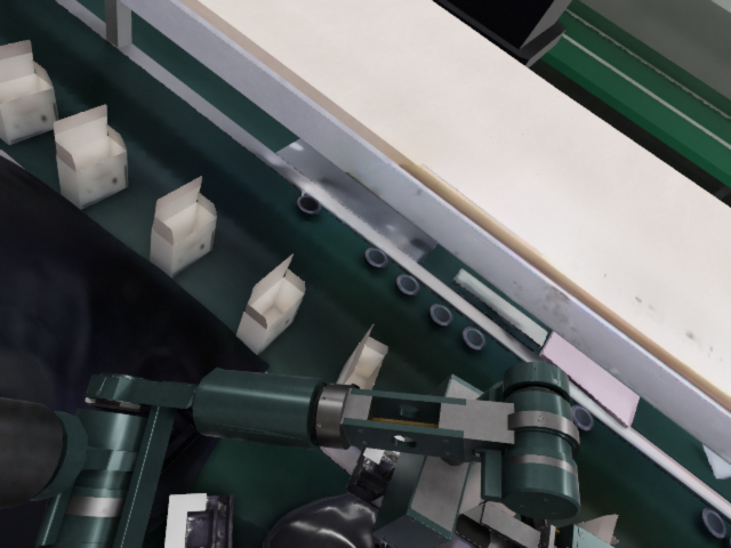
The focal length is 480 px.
**Would you say pixel column 682, row 458 is behind the white carton at column 259, row 324, depth-wise, from the camera's view?**
yes

**Would you say pixel column 450, row 442 is behind pixel column 171, row 472, depth-wise, from the camera's view?**
no

**Would you say pixel column 434, row 500 is behind pixel column 169, row 190, depth-wise, from the camera's view?**
no

**Would you say pixel column 121, row 118 is behind pixel column 313, row 152, depth-wise, from the camera's view?**
no

**Distance, pixel column 450, row 442 to the white carton at column 259, row 324, in centimeters? Roughly is fine.**
They're about 50cm apart.

